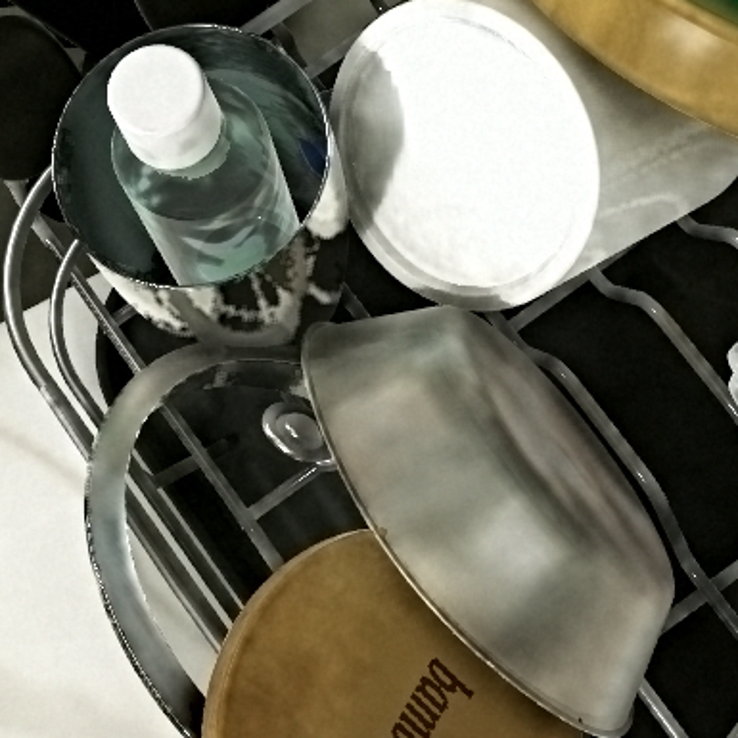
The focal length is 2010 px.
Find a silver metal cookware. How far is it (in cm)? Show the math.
Pixel: (558, 537)
Endpoints: (360, 320), (638, 690)
Apparent span = √((638 − 360)² + (690 − 320)²) = 463 px
Real span ≈ 11.2 cm
Depth = focal length × real span ÷ apparent span = 2010 × 11.2 ÷ 463 = 48.6 cm
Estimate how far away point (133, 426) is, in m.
0.482
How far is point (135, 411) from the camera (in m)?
0.487
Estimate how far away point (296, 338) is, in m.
0.542
